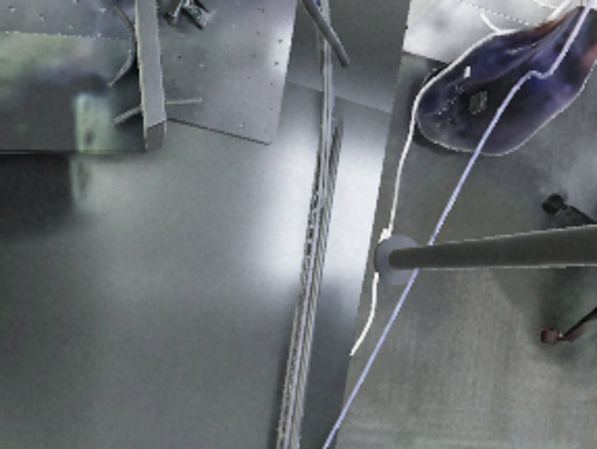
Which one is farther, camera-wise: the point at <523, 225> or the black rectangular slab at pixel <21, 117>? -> point at <523, 225>
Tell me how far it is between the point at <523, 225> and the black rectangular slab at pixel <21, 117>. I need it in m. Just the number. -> 1.52
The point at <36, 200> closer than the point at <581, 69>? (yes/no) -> Yes
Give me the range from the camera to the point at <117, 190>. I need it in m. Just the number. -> 0.61
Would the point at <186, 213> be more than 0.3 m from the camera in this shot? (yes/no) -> Yes
